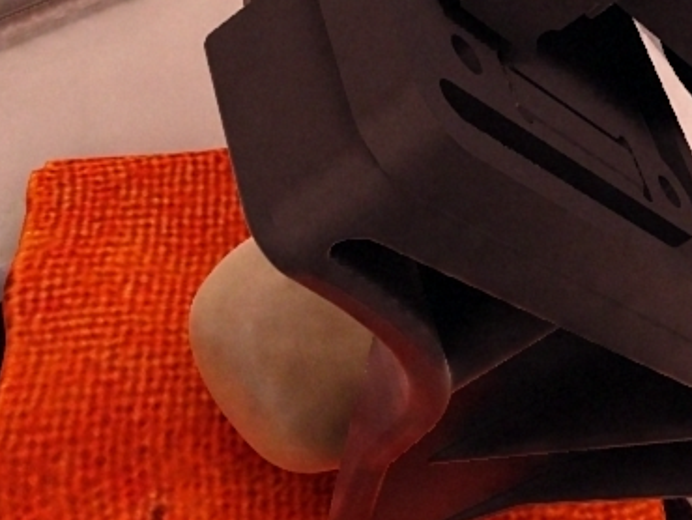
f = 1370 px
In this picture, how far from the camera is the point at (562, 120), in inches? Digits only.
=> 4.2
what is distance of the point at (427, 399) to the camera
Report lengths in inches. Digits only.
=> 5.2
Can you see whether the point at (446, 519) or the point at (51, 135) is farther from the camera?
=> point at (51, 135)
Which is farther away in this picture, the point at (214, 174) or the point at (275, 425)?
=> point at (214, 174)
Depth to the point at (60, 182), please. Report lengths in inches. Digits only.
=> 9.9
